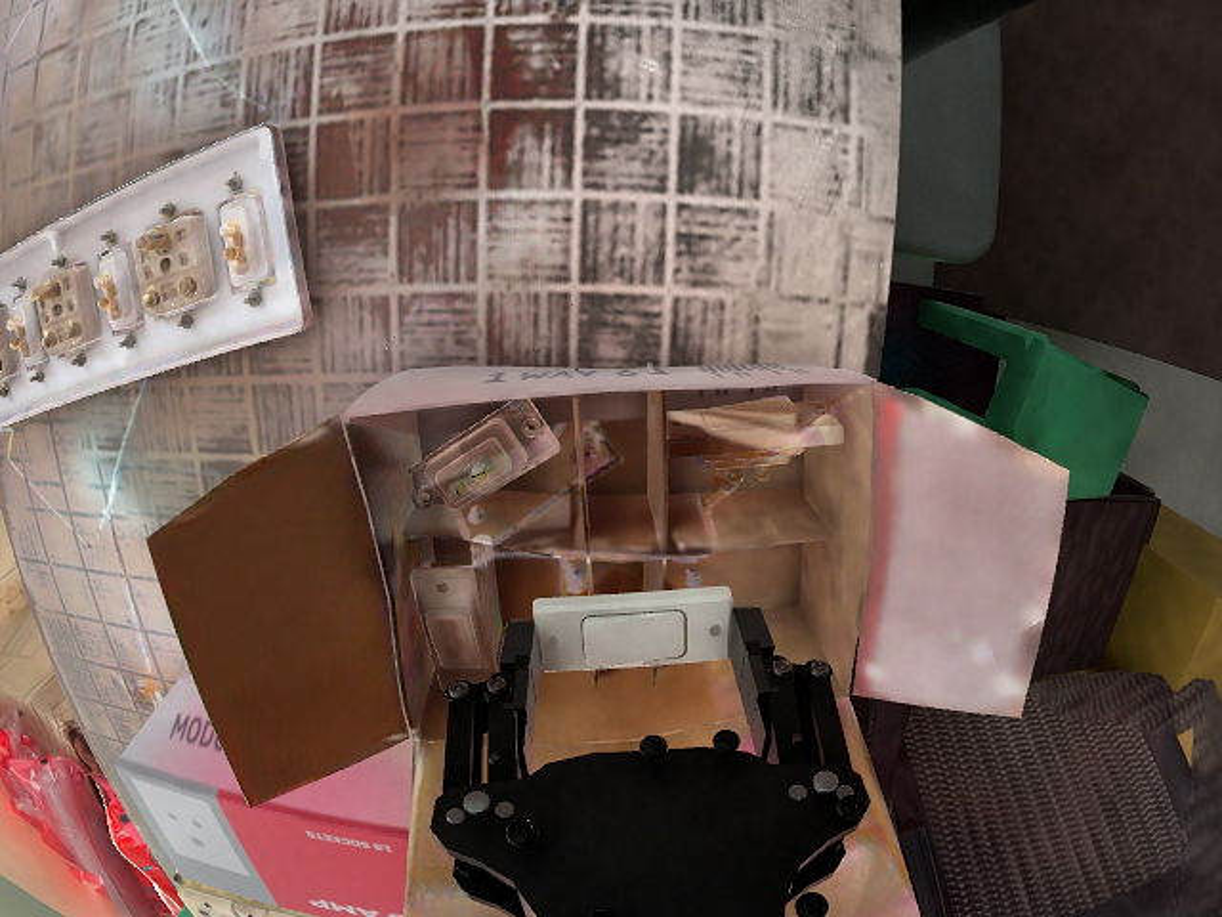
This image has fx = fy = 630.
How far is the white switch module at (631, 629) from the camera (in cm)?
18.1
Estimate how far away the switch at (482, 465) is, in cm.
22.0
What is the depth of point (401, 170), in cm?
20.3
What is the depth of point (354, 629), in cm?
17.2
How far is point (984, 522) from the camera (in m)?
0.154
